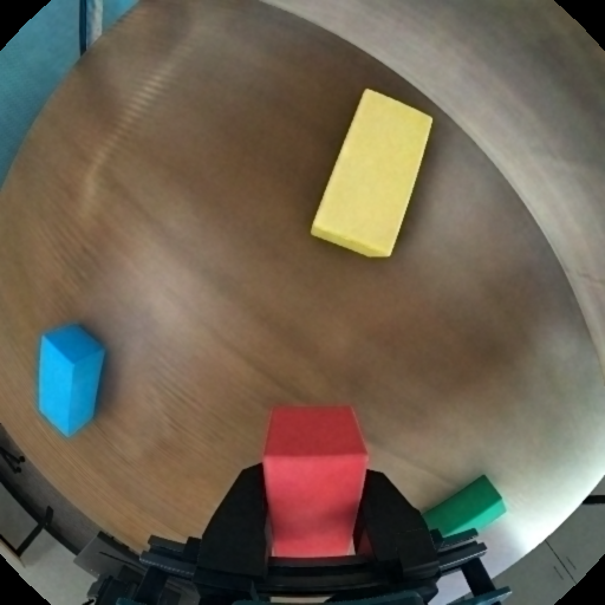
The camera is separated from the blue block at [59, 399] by 10.2 centimeters.
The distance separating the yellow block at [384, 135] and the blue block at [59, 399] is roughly 20.4 centimeters.
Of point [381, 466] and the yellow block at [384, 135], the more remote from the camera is point [381, 466].
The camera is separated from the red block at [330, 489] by 6.6 centimeters.
